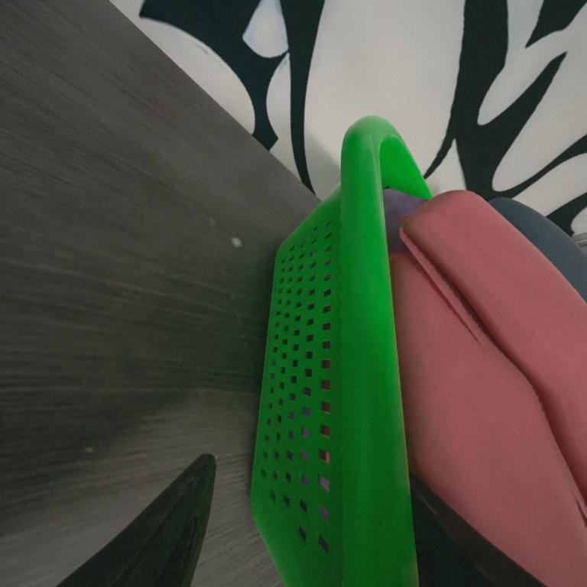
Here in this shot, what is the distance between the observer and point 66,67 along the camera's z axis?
0.332 feet

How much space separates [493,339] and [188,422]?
5.41 inches

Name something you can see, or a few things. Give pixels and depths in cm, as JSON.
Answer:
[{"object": "green basket", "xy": [368, 541], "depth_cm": 4.1}]

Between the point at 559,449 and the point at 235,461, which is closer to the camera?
the point at 559,449

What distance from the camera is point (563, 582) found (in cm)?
5.3

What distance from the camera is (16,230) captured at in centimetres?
7.9

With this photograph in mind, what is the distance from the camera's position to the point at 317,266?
106 mm

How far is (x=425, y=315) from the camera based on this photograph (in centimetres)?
7.7

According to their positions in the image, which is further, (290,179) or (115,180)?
(290,179)

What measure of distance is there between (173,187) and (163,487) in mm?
152

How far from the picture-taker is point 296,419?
0.092 m

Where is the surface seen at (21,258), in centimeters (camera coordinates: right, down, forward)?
(-10.1, -1.3, 7.8)

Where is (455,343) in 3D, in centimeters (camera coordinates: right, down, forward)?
(5.8, 1.8, 7.5)

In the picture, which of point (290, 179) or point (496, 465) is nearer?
point (496, 465)

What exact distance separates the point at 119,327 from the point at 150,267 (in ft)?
0.105

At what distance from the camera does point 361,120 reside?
0.298ft

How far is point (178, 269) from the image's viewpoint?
0.117 m

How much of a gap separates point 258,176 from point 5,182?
0.462ft
